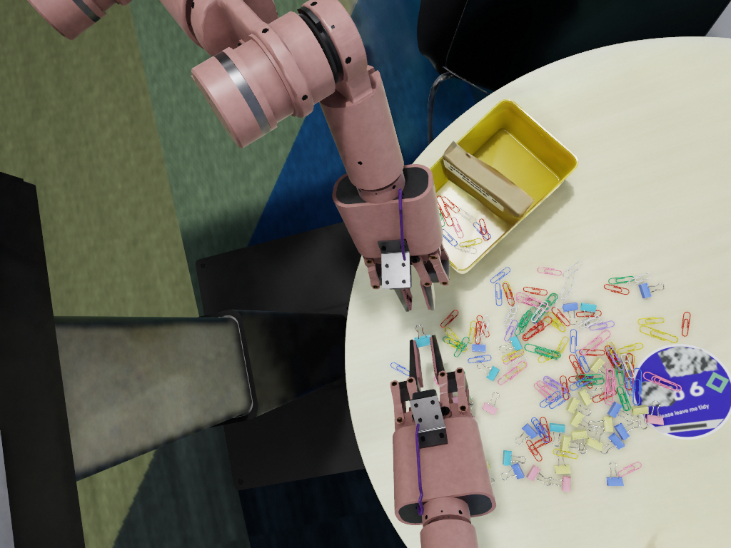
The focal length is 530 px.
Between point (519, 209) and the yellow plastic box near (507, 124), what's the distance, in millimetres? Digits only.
165
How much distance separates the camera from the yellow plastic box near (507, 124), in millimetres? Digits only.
753
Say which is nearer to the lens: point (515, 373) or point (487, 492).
point (487, 492)
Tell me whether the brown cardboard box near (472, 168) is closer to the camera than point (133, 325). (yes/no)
no
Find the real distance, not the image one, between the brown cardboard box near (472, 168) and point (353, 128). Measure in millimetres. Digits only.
321
